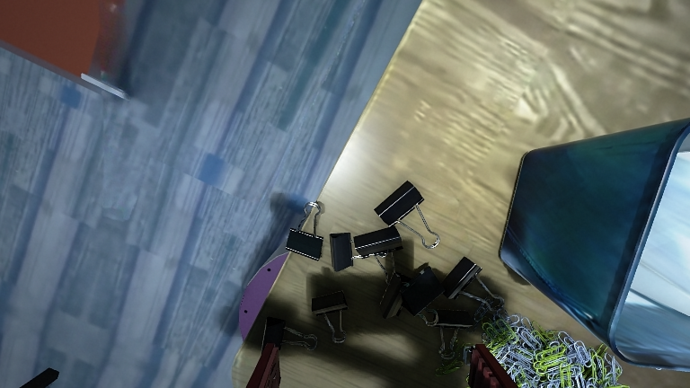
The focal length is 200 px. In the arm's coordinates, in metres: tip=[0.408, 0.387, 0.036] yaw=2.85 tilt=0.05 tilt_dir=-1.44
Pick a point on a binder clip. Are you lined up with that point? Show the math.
Binder clip: at (317, 307)
Going straight down, the gripper lands at: (362, 263)
Error right in the picture ≈ -0.043 m
Error up in the picture ≈ -0.039 m
Picture right, in the arm's axes = (cos(yaw), sin(yaw)) = (cos(2.85), sin(2.85)) = (-0.958, 0.287)
Picture up, in the arm's axes = (-sin(yaw), cos(yaw)) = (-0.287, -0.958)
Move = error right × picture right + error up × picture up = -0.043 × (-0.958, 0.287) + (-0.039) × (-0.287, -0.958) = (0.052, 0.025) m
New position = tip + move = (0.408, 0.387) + (0.052, 0.025) = (0.460, 0.412) m
Length of the move = √(0.052² + 0.025²) = 0.058 m
Lined up (within 0.02 m)? 0.058 ≥ 0.02, so no
